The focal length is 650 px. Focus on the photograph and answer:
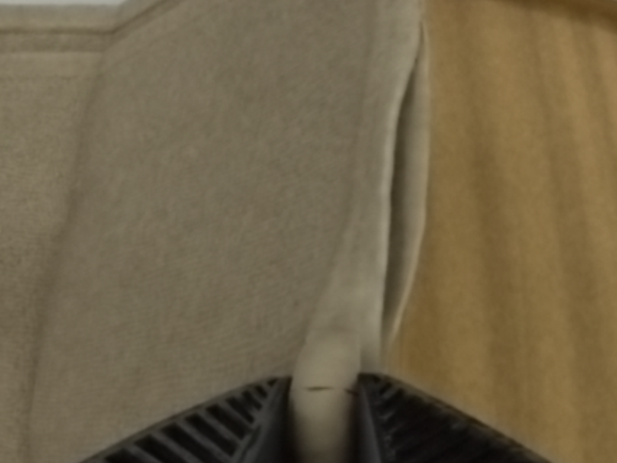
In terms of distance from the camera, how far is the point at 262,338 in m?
0.13

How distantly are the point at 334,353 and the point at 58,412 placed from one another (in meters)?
0.15

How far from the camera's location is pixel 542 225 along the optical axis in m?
0.28

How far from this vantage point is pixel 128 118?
241 mm

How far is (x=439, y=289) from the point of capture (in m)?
0.26

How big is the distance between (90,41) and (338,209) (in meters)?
0.21

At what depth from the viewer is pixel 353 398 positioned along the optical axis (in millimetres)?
88

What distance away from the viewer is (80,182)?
254 millimetres

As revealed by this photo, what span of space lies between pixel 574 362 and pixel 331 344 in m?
0.20

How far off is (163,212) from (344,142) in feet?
0.24

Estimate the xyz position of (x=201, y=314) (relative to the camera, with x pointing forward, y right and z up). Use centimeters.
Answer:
(16.3, -2.8, -2.1)

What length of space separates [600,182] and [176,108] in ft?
0.67

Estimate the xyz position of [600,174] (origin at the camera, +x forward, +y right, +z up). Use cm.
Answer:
(30.0, 14.4, 3.2)

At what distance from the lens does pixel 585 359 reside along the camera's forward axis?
0.26m

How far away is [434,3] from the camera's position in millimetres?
327

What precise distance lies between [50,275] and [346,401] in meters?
0.19

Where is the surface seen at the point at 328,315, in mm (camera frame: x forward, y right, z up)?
(108, 3, -14)

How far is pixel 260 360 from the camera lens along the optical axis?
4.99 inches
